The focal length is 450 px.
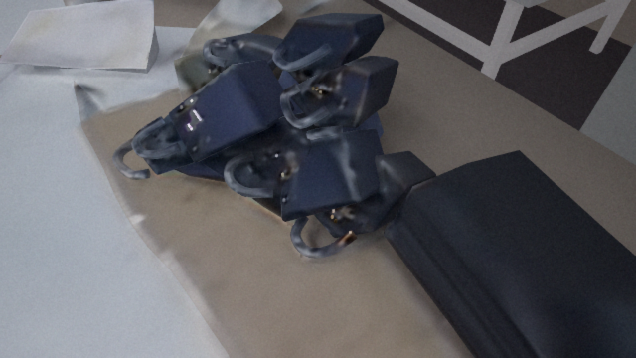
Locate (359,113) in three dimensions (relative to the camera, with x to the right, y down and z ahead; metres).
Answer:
(0.084, -0.132, 0.922)

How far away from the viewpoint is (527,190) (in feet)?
2.916

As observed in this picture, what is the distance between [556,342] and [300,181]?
509 mm

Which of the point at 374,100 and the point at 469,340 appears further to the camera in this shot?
the point at 374,100

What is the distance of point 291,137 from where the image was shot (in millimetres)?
931

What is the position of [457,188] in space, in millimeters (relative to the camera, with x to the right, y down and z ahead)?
(271, 18, 881)

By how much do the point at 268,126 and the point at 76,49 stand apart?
2.224ft

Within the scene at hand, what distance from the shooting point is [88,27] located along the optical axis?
122.8 cm

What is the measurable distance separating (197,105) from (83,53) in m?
0.497

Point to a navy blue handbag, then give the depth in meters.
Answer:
[252,87], 0.965 meters

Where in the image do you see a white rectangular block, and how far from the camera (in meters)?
(102, 31), 1.227 meters

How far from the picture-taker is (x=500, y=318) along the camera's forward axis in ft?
2.373

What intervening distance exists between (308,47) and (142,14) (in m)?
0.530

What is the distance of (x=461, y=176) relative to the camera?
2.953 feet

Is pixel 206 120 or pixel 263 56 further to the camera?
pixel 263 56

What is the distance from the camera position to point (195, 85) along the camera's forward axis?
1.182 m

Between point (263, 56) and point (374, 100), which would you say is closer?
point (374, 100)

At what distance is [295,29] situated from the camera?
1.040m

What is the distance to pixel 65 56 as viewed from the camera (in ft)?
4.020
